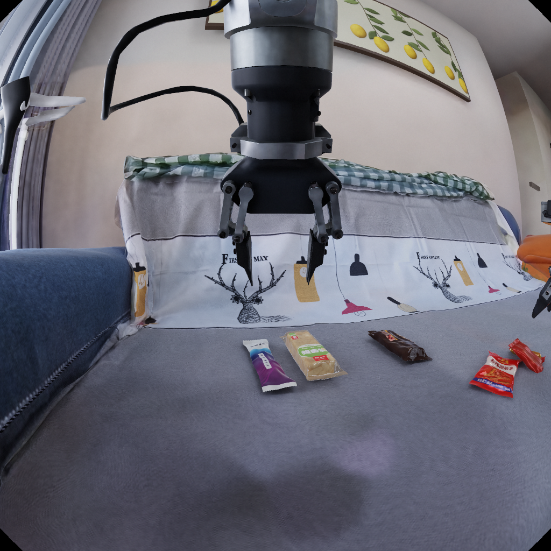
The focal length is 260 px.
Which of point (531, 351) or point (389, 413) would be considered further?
point (531, 351)

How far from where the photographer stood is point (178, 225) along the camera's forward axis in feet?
2.040

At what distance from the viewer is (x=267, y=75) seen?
11.6 centimetres

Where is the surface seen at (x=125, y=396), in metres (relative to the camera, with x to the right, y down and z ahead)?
(-0.171, 0.138, 0.236)

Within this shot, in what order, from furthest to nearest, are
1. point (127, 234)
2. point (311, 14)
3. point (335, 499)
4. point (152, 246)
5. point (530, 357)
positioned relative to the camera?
point (152, 246)
point (127, 234)
point (530, 357)
point (335, 499)
point (311, 14)

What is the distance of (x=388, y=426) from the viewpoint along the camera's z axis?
196 millimetres

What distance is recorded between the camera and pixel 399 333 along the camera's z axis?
442 mm

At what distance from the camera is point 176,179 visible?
652 mm

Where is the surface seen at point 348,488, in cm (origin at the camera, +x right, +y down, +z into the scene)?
(5.1, 14.9, 13.2)

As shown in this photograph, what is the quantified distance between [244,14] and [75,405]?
13.45 inches

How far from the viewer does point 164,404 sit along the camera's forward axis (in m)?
0.233

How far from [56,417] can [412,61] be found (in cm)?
184.4

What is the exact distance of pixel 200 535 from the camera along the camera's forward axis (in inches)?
3.58

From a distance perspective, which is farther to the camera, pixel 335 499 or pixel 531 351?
pixel 531 351

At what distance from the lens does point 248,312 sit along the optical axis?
0.591 meters

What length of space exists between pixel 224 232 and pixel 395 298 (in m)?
0.588

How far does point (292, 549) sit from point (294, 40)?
286 mm
